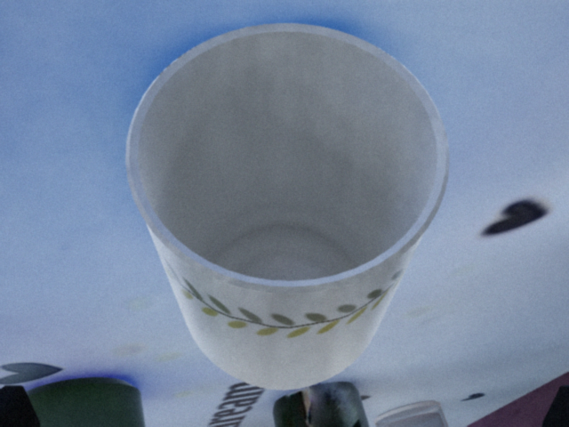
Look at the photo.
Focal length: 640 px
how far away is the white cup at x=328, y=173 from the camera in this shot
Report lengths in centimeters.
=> About 18.7 cm.
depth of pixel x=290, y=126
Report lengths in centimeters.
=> About 17.2 cm.
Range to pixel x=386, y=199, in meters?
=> About 0.170 m.
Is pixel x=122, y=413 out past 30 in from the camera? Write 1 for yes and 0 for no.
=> 0
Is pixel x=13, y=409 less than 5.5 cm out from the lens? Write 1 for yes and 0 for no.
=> 0
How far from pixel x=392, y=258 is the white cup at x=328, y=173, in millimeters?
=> About 74 mm.
